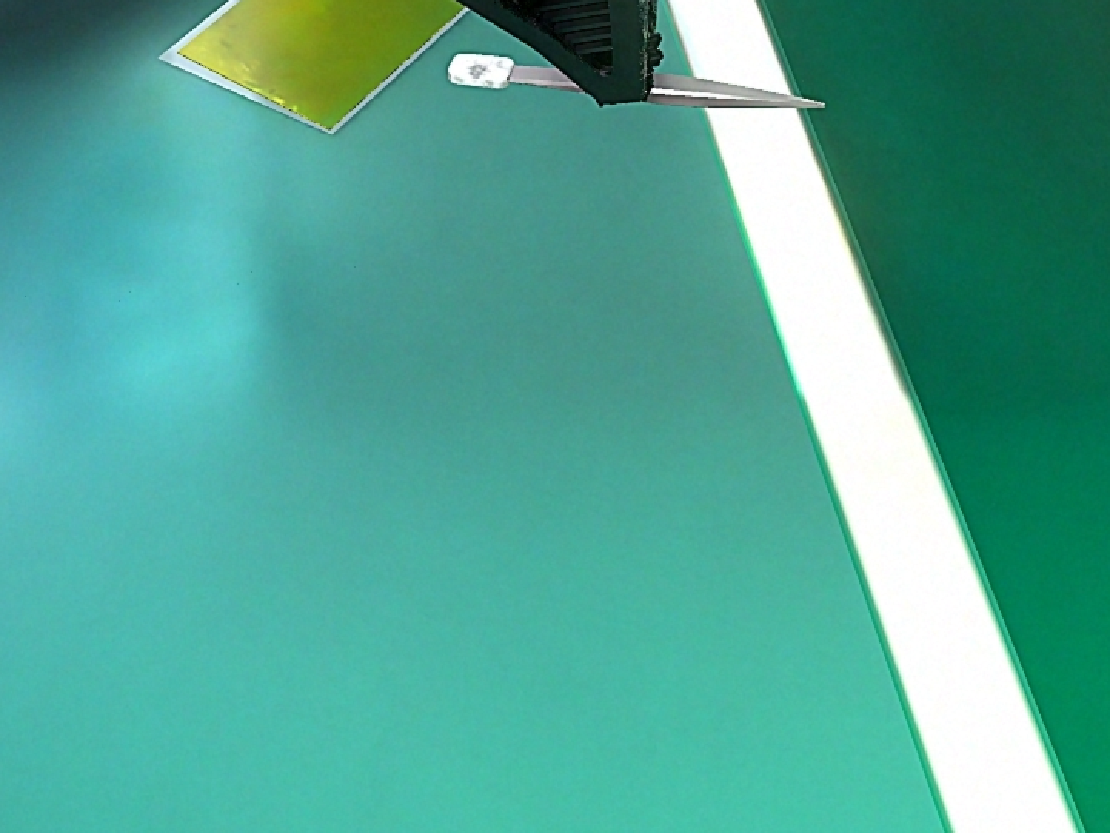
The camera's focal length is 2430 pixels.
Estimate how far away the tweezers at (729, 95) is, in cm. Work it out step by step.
Real size ~ 5.4 cm
Endpoints: (652, 88), (823, 105)
Size in pixels = sqrt((823 - 652)**2 + (105 - 88)**2) = 172 px
Depth = focal length * real size / size in pixels = 2430 * 5.4 / 172 = 76.3 cm
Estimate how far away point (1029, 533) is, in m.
0.76
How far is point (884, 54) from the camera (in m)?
0.92
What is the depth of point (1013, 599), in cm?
73.8
